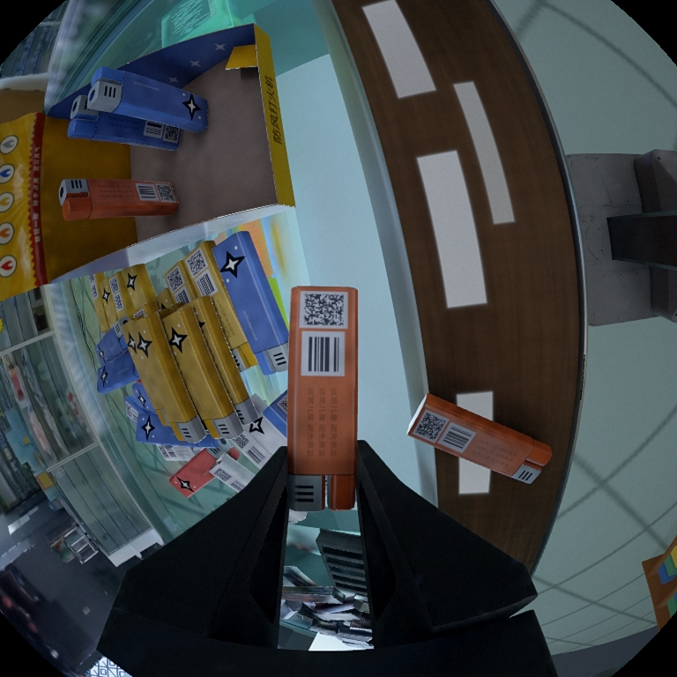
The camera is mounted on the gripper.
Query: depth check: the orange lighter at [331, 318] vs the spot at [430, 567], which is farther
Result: The orange lighter at [331, 318].
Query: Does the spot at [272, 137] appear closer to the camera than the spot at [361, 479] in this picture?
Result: No.
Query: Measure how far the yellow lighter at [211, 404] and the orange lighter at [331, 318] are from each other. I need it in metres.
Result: 0.10 m.
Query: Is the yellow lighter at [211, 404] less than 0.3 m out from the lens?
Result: Yes.
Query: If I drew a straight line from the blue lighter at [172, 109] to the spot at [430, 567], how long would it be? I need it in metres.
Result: 0.21 m.
